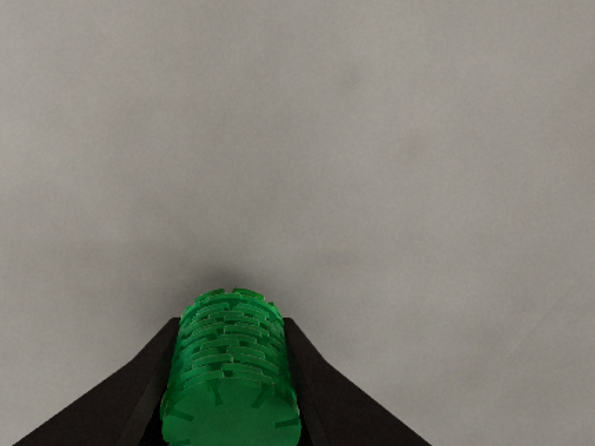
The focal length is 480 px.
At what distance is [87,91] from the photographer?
125mm

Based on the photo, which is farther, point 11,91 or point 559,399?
point 559,399

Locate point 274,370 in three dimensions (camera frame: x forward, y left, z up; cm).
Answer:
(11.7, 0.6, -3.6)

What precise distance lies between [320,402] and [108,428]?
42mm

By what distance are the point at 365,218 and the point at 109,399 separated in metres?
0.093

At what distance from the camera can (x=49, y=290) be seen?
15.4 cm

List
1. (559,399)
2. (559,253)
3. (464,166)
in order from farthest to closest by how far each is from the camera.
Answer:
(559,399), (559,253), (464,166)

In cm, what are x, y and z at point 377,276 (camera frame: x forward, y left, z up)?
(16.6, -2.7, -1.8)

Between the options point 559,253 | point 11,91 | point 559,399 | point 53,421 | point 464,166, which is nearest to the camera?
point 53,421

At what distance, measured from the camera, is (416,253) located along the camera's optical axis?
164 mm

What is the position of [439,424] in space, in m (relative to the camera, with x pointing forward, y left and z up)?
(0.207, -0.058, -0.083)

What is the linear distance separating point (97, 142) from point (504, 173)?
123 millimetres

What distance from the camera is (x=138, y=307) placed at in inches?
6.36

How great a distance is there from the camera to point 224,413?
0.367 feet

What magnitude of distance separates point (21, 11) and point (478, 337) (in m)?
0.181

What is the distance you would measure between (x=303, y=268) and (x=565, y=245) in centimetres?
8.7

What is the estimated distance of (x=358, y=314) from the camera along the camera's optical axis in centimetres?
17.4

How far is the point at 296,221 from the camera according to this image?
0.152 meters

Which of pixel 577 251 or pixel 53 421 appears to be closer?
pixel 53 421

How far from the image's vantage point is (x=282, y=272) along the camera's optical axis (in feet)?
0.529

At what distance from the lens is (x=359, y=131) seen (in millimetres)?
140

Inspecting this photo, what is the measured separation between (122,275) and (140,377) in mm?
58

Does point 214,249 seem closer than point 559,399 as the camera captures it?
Yes
